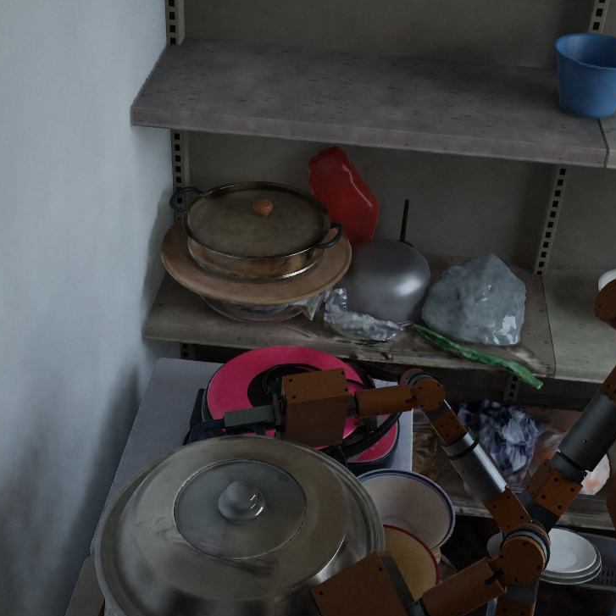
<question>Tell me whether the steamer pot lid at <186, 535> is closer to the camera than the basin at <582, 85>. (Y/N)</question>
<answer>Y</answer>
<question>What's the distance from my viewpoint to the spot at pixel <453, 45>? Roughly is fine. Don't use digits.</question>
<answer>two hundred nine centimetres</answer>
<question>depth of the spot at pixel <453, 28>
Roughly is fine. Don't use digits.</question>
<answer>two hundred seven centimetres</answer>
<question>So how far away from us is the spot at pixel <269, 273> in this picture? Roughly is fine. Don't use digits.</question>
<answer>two hundred five centimetres</answer>
